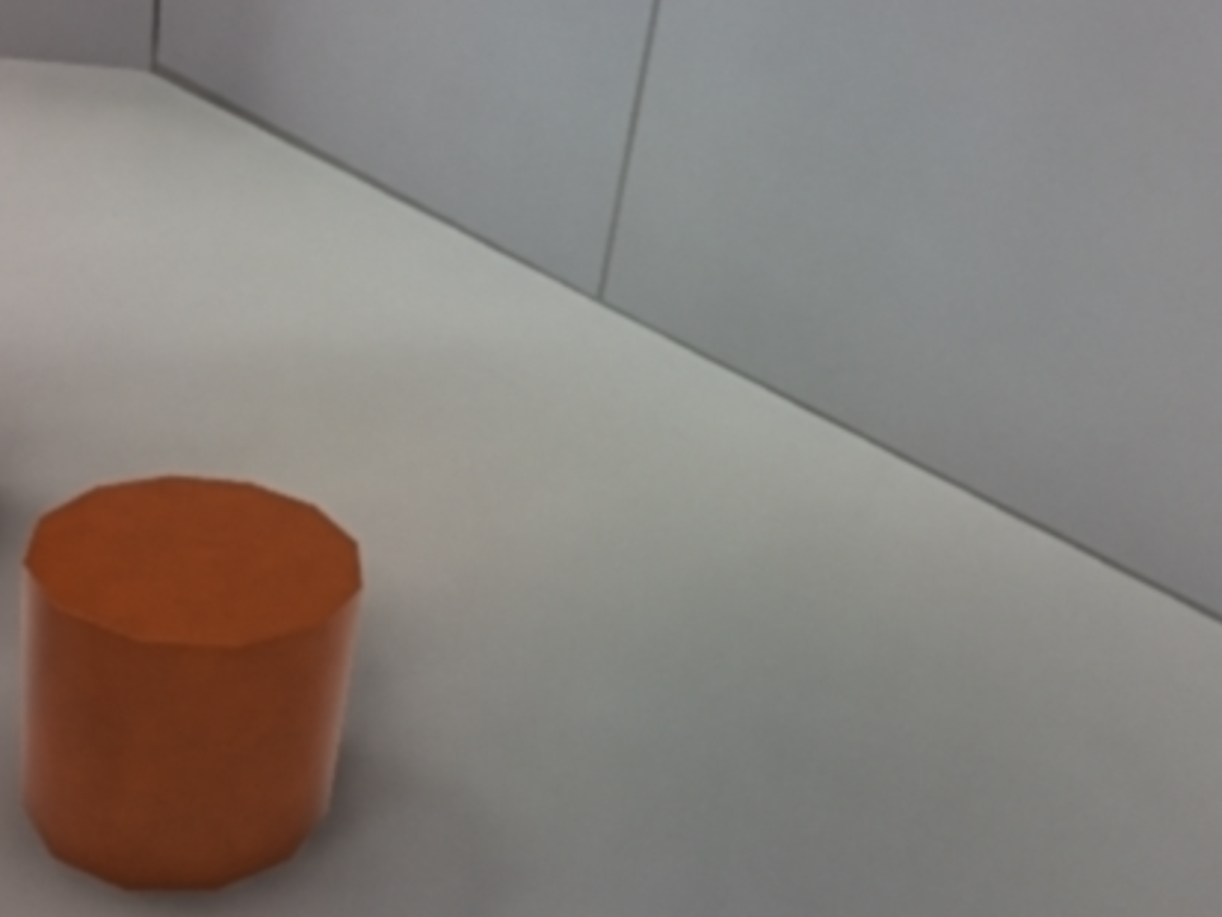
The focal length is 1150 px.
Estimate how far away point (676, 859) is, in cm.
17.7
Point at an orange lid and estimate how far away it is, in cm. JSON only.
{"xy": [202, 649], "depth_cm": 13.4}
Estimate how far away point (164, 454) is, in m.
0.261
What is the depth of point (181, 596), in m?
0.141
